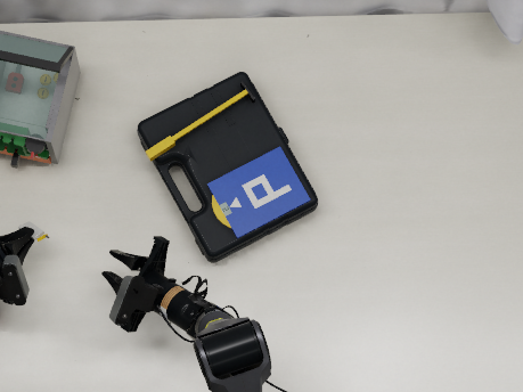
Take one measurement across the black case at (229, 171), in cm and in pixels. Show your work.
Physical span ≈ 27.1 cm
Opposite edges: (191, 97), (264, 236)
Span in the image = √((264 − 191)² + (236 − 97)²) = 157 px
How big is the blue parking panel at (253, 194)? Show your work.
Physical span ≈ 15.2 cm
Opposite edges: (215, 214), (295, 173)
Span in the image = √((295 − 215)² + (214 − 173)²) = 90 px
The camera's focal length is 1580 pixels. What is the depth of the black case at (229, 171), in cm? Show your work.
Depth = focal length × physical span / span in the image = 1580 × 27.1 / 157 = 272.7 cm
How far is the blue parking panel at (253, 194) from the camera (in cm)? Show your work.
Depth = focal length × physical span / span in the image = 1580 × 15.2 / 90 = 266.8 cm
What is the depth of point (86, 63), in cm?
273.9
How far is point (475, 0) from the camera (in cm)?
275.9
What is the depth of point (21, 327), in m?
2.64
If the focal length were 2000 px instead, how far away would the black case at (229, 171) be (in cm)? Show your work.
Depth = focal length × physical span / span in the image = 2000 × 27.1 / 157 = 345.2 cm
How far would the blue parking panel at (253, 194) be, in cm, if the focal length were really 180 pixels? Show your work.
Depth = focal length × physical span / span in the image = 180 × 15.2 / 90 = 30.4 cm
